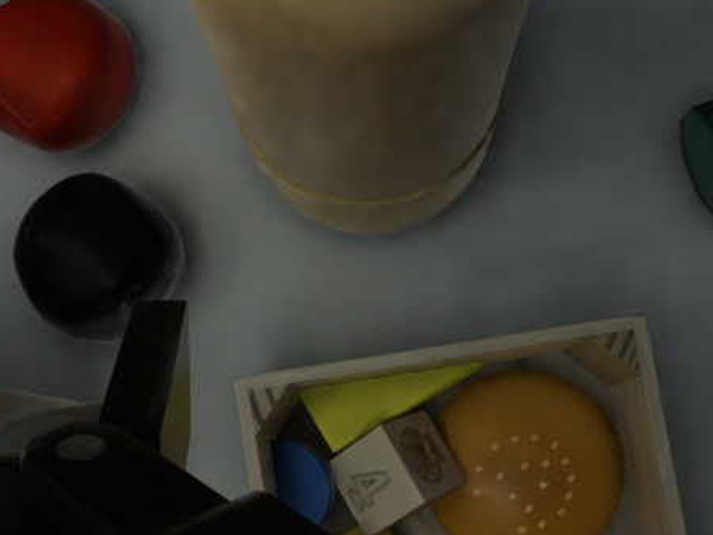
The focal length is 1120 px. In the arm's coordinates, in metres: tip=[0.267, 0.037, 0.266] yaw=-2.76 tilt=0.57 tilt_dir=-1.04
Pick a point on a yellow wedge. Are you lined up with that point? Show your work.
Yellow wedge: at (341, 422)
Spot straight below the gripper: (426, 396)
Error right in the image ≈ -0.029 m
Error up in the image ≈ -0.009 m
Image right, in the arm's axes = (cos(yaw), sin(yaw)) = (cos(-2.76), sin(-2.76)) = (-0.928, -0.372)
Image up, in the arm's axes = (-sin(yaw), cos(yaw)) = (0.372, -0.928)
Move = error right × image right + error up × image up = -0.029 × (-0.928, -0.372) + (-0.009) × (0.372, -0.928) = (0.024, 0.019) m
New position = tip + move = (0.267, 0.037) + (0.024, 0.019) = (0.291, 0.056) m
Length of the move = √(0.024² + 0.019²) = 0.031 m
Lined up (within 0.02 m)? 0.031 ≥ 0.02, so no
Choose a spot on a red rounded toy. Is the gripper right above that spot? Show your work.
Red rounded toy: at (64, 90)
Spot straight below the gripper: (426, 396)
Error right in the image ≈ -0.126 m
Error up in the image ≈ 0.104 m
Image right, in the arm's axes = (cos(yaw), sin(yaw)) = (cos(-2.76), sin(-2.76)) = (-0.928, -0.372)
Image up, in the arm's axes = (-sin(yaw), cos(yaw)) = (0.372, -0.928)
Move = error right × image right + error up × image up = -0.126 × (-0.928, -0.372) + 0.104 × (0.372, -0.928) = (0.156, -0.050) m
New position = tip + move = (0.267, 0.037) + (0.156, -0.050) = (0.423, -0.013) m
Length of the move = √(0.156² + (-0.050)²) = 0.164 m
Lined up (within 0.02 m)? 0.164 ≥ 0.02, so no
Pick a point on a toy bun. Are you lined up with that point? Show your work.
Toy bun: at (521, 500)
Spot straight below the gripper: (426, 396)
Error right in the image ≈ 0.033 m
Error up in the image ≈ -0.035 m
Image right, in the arm's axes = (cos(yaw), sin(yaw)) = (cos(-2.76), sin(-2.76)) = (-0.928, -0.372)
Image up, in the arm's axes = (-sin(yaw), cos(yaw)) = (0.372, -0.928)
Move = error right × image right + error up × image up = 0.033 × (-0.928, -0.372) + (-0.035) × (0.372, -0.928) = (-0.044, 0.020) m
New position = tip + move = (0.267, 0.037) + (-0.044, 0.020) = (0.223, 0.057) m
Length of the move = √((-0.044)² + 0.020²) = 0.048 m
Lined up (within 0.02 m)? 0.048 ≥ 0.02, so no
